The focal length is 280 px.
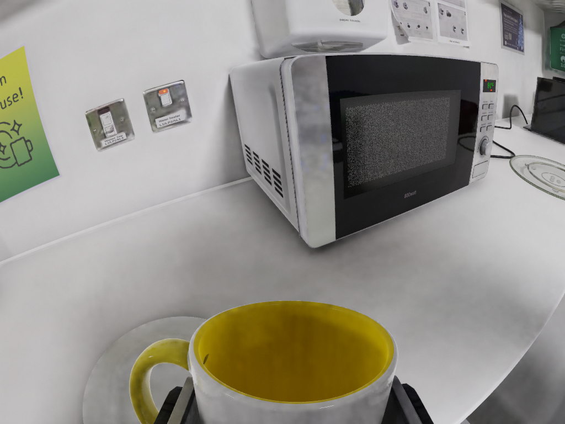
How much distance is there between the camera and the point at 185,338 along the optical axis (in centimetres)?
25.9

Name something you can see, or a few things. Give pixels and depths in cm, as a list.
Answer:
- microwave (323, 156): 31.1 cm

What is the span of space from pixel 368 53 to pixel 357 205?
0.195m

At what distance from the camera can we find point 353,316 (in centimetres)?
12.5

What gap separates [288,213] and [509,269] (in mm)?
330

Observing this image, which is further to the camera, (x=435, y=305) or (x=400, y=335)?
(x=435, y=305)

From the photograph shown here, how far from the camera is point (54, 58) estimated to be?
343mm

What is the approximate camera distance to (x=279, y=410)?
0.202ft

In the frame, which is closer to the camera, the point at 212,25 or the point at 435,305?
the point at 435,305

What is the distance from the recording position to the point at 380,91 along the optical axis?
30.0 cm

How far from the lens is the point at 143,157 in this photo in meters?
0.510

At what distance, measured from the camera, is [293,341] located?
0.141 meters

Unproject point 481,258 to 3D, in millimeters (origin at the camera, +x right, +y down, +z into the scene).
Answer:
(275, 64, 311)

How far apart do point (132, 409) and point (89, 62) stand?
552 mm

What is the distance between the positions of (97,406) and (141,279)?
0.681 ft

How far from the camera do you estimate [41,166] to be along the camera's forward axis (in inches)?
16.39

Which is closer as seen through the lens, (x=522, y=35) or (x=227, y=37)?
(x=227, y=37)

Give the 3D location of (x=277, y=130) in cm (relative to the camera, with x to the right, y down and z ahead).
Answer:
(-0.6, -10.1, 33.4)
